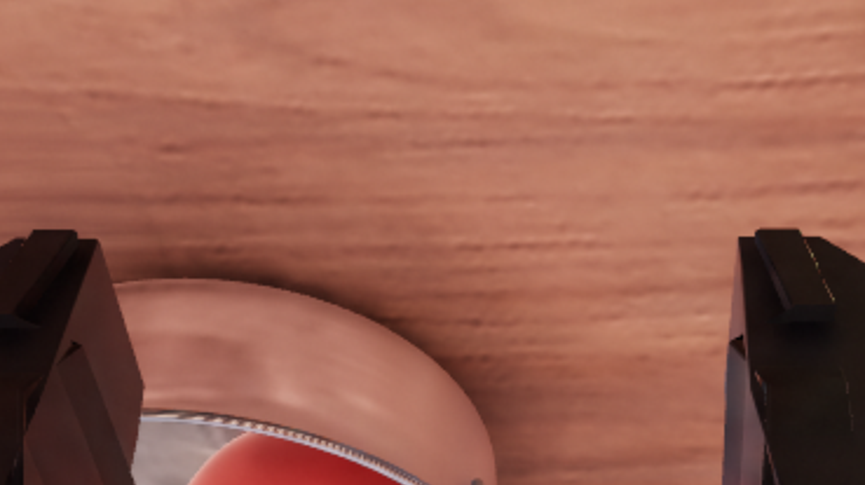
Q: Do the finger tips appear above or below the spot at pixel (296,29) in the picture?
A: below
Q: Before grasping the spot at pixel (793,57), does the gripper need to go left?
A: no
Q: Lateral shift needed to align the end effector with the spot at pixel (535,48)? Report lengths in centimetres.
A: right by 0.7
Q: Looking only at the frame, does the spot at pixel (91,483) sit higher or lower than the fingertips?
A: lower
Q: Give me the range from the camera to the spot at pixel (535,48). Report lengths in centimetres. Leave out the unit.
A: 20.8
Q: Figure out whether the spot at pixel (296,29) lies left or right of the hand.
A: left
